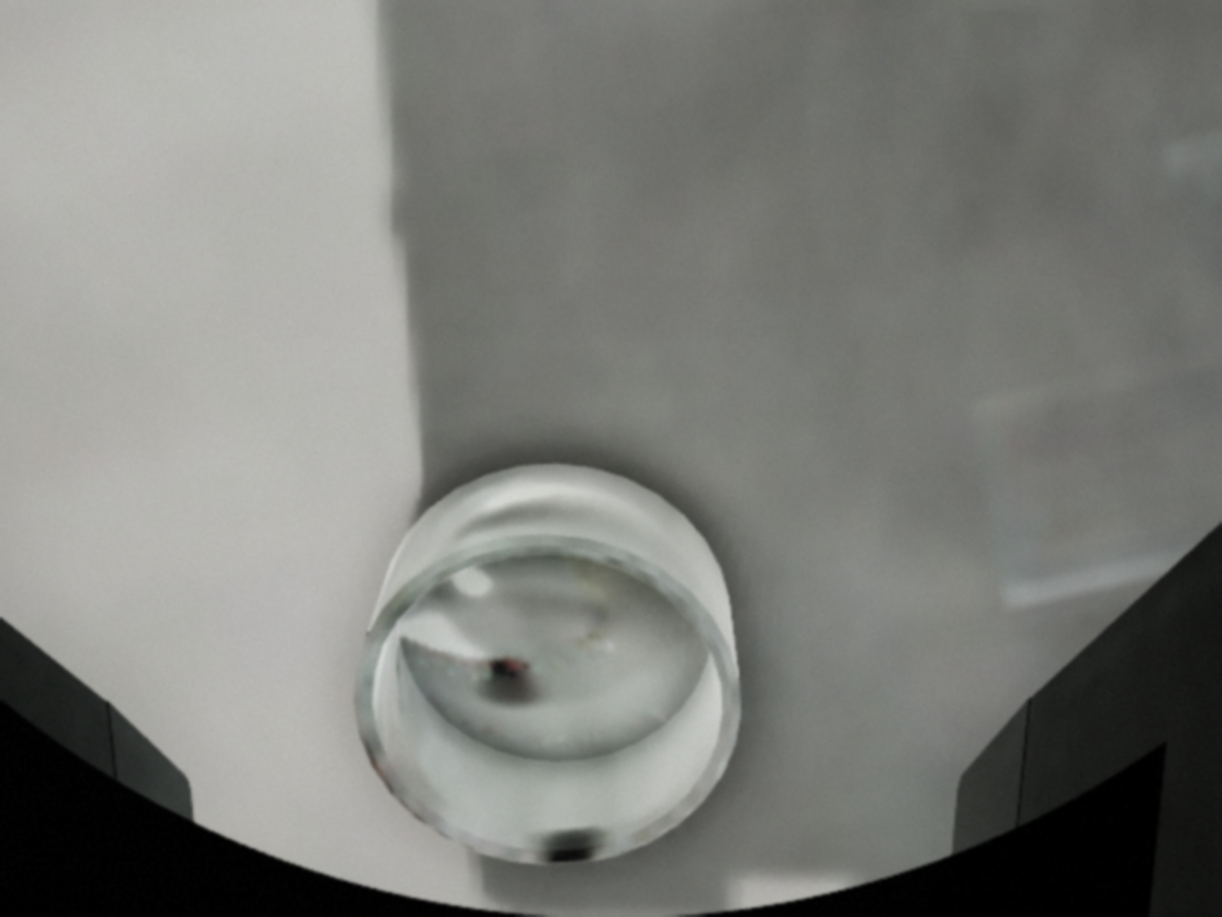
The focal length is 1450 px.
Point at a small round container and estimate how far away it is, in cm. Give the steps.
Position in the image: (571, 692)
Edge pixels: (547, 464), (547, 865)
Size in the image = 865 - 464 = 401 px
Physical size ≈ 3.4 cm
Depth = focal length * physical size / size in the image = 1450 * 3.4 / 401 = 12.3 cm
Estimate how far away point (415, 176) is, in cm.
11.5
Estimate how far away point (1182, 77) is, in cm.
11.1
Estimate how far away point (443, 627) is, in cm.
12.8
